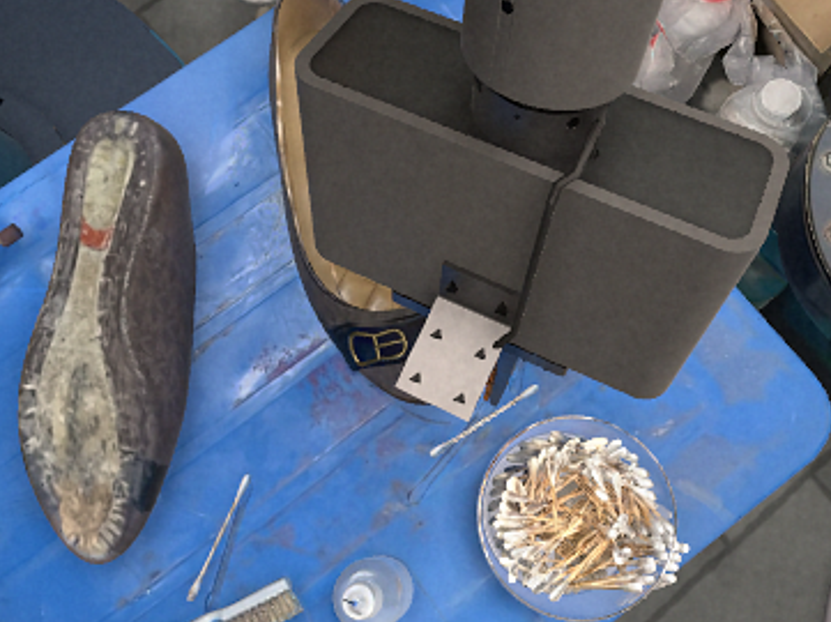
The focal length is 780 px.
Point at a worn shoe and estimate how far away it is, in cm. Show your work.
Pixel: (139, 325)
Edges: (71, 551), (157, 122)
Span in pixels = √((157 − 71)² + (551 − 122)²) = 438 px
Actual span ≈ 22.9 cm
Depth = focal length × actual span / span in pixels = 780 × 22.9 / 438 = 40.8 cm
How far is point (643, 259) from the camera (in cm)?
21.0
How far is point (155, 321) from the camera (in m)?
0.418
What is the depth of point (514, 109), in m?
0.197
